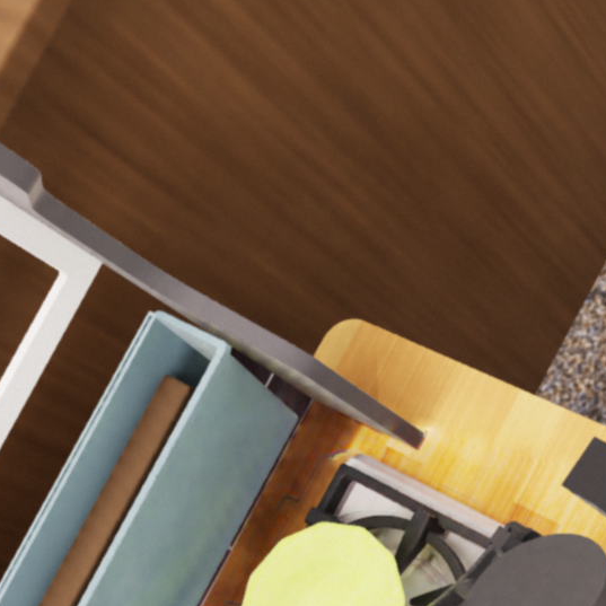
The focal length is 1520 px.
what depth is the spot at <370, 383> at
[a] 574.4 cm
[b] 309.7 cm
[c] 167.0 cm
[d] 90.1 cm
d
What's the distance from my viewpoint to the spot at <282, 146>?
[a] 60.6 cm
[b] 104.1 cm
b
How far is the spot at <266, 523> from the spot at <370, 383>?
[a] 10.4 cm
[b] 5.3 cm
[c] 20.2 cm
a
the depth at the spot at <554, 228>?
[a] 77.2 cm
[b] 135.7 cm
b
